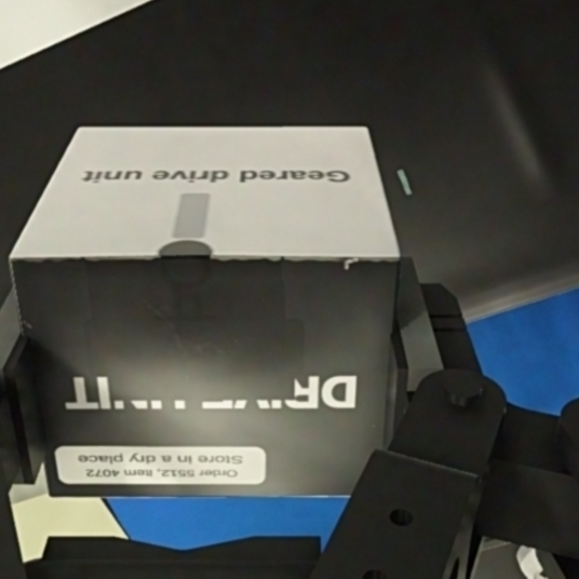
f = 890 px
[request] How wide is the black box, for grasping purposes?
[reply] 5.7 cm
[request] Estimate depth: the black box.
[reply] 13.4 cm
